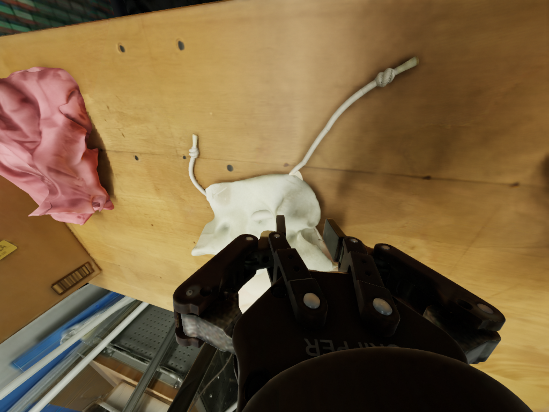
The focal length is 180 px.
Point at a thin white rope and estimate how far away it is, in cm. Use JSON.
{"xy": [381, 78], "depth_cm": 14.8}
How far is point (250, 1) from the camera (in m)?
0.153
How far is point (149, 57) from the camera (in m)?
0.198
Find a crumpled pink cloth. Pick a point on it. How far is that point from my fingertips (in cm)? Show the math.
Where the fingertips would meet: pixel (304, 227), depth ≈ 16.9 cm
Crumpled pink cloth: pixel (61, 158), depth ≈ 24.0 cm
Ahead = object depth - fingertip depth = 24.0 - 16.9 = 7.1 cm
Right of the fingertips ≈ -31.5 cm
Down from the fingertips ≈ -8.4 cm
Distance = √(ahead² + right² + down²) = √(7.1² + (-31.5)² + (-8.4)²) = 33.4 cm
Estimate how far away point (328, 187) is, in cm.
21.1
